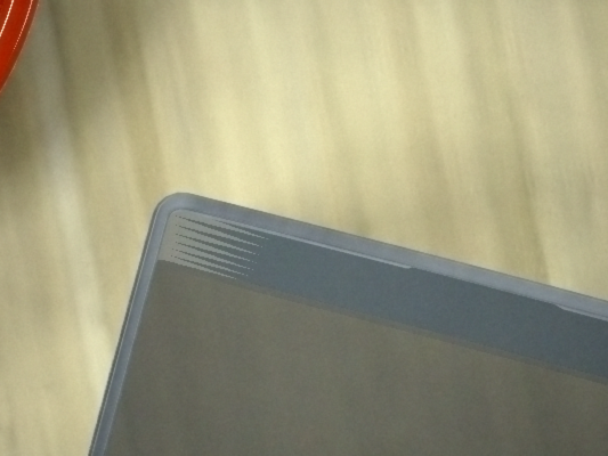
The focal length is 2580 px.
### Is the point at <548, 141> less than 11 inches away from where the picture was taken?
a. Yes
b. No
b

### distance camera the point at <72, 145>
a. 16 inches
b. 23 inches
b

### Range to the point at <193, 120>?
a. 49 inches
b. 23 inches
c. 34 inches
b

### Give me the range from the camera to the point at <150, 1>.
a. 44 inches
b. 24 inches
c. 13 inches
b

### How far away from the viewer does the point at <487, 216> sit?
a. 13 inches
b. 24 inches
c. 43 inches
b

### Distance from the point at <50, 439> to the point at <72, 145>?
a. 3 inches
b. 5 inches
a

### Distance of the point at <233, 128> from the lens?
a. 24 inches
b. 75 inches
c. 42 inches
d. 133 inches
a

